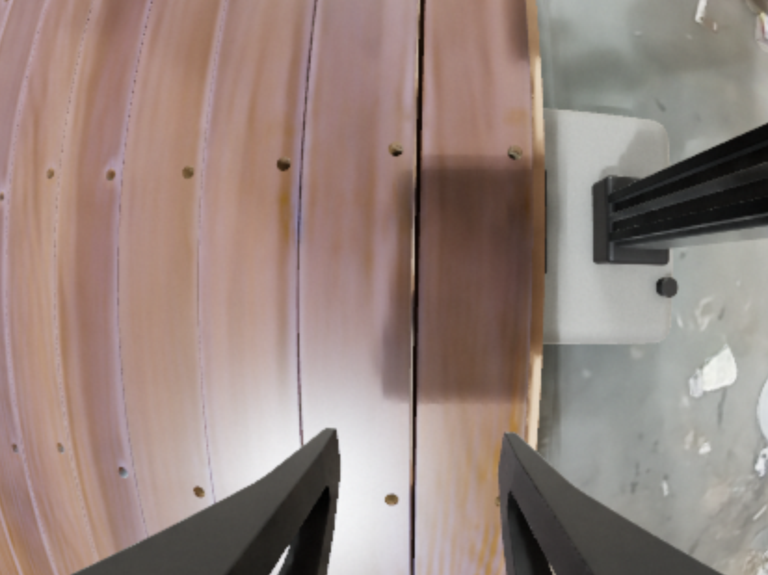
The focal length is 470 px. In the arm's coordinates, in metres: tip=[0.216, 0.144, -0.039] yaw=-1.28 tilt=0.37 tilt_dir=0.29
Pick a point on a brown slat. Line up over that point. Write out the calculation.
Brown slat: pixel (469, 26)
Going straight down, the gripper lands at: (422, 399)
Error right in the image ≈ 0.015 m
Error up in the image ≈ 0.138 m
Image right, in the arm's axes = (cos(yaw), sin(yaw)) = (cos(-1.28), sin(-1.28)) = (0.287, -0.958)
Image up, in the arm's axes = (-sin(yaw), cos(yaw)) = (0.958, 0.287)
Move = error right × image right + error up × image up = 0.015 × (0.287, -0.958) + 0.138 × (0.958, 0.287) = (0.137, 0.025) m
New position = tip + move = (0.216, 0.144) + (0.137, 0.025) = (0.353, 0.169) m
Length of the move = √(0.137² + 0.025²) = 0.139 m
Already lined up (within 0.02 m)? 0.139 ≥ 0.02, so no
